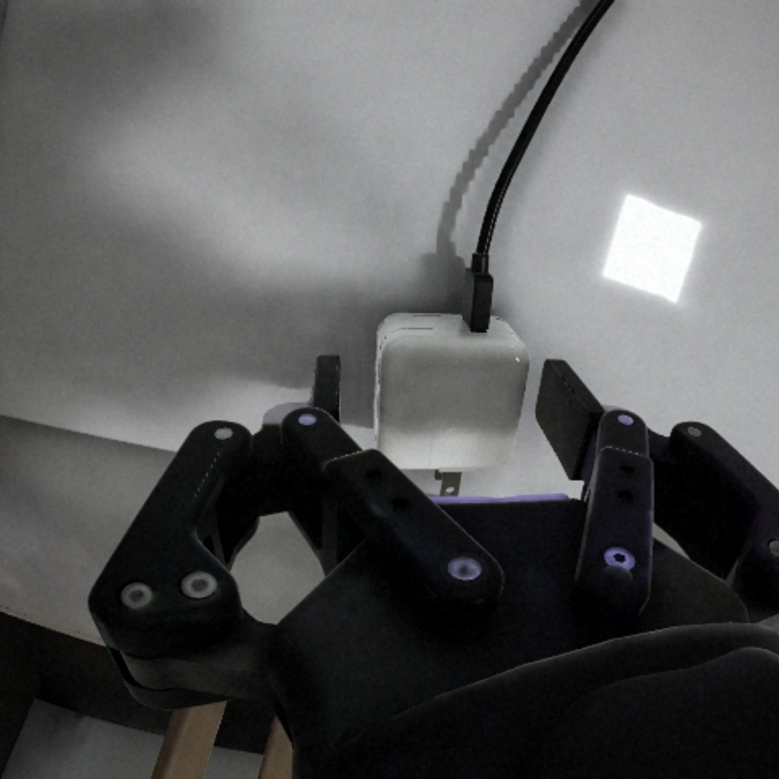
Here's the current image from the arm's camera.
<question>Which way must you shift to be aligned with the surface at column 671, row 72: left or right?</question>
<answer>right</answer>
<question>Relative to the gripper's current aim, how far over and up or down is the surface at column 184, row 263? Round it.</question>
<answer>left 8 cm, then up 4 cm</answer>
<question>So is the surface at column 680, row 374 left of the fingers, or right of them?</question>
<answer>right</answer>
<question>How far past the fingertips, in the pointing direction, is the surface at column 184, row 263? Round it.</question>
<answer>1 cm</answer>
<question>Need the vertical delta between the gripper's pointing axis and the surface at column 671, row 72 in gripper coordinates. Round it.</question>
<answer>up 11 cm</answer>
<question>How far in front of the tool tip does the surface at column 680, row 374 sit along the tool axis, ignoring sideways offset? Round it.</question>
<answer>1 cm</answer>
